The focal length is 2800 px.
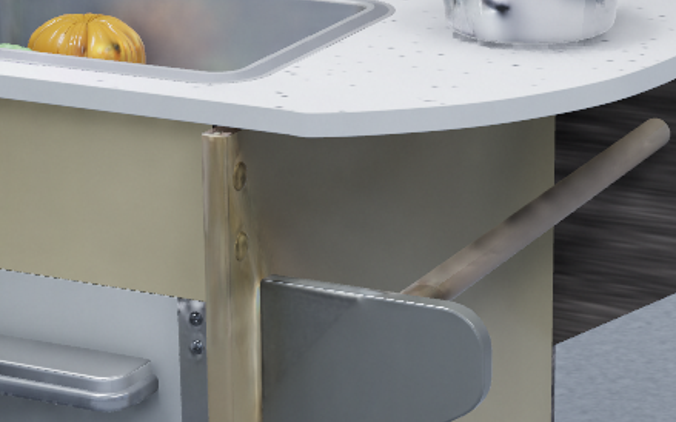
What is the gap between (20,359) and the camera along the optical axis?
1.333 m

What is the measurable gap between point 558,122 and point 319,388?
37.2cm

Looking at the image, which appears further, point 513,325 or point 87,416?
point 513,325

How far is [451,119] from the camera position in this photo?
1.262 m

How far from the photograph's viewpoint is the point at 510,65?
132.6 centimetres

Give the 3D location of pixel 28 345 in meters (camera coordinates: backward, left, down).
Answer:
(-1.351, 0.150, 0.065)

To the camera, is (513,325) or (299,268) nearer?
(299,268)

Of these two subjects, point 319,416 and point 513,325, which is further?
point 513,325

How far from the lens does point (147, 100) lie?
1287mm

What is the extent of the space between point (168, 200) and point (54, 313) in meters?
0.093

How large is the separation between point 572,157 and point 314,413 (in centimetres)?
37.0

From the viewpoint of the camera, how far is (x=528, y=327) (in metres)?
1.629

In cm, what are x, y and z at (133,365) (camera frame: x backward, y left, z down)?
(-132.4, 9.7, 7.3)

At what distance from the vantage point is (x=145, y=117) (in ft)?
4.249

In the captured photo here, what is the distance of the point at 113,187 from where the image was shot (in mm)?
1314

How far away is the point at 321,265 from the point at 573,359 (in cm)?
114.6

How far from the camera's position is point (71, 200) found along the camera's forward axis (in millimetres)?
1327
